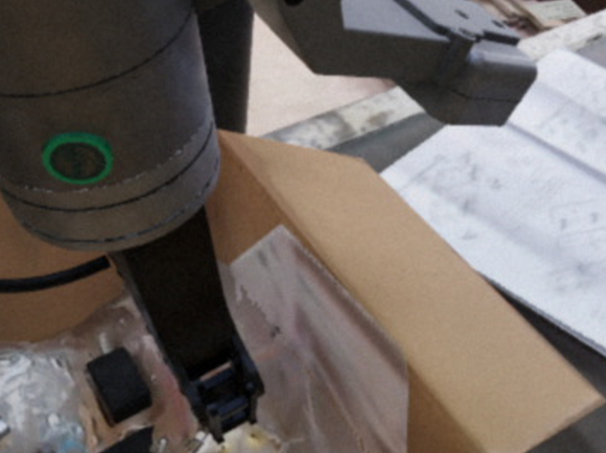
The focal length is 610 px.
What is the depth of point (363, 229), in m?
0.361
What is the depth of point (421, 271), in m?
0.358
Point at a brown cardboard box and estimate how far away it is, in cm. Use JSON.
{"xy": [296, 237], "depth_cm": 31.5}
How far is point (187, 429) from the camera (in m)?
0.362
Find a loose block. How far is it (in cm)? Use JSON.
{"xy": [129, 393], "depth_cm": 35.2}
